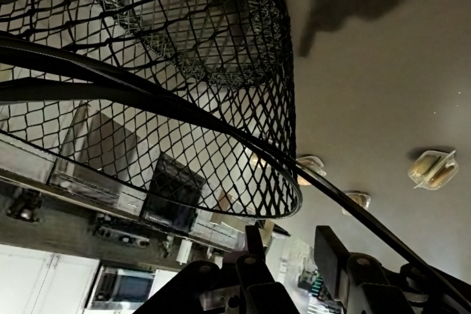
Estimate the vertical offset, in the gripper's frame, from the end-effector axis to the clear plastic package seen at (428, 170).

17mm up.

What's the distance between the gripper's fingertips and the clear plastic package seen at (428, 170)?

184mm.

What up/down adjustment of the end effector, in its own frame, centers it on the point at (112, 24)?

132mm up.

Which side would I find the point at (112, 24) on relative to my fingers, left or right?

Left.

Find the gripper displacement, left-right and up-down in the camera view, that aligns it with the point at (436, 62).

91mm right, 98mm up.

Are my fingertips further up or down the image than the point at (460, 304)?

Up.

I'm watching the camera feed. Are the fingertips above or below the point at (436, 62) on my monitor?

Below.

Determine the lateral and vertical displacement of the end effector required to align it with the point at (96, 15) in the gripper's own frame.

131mm left, 137mm up.

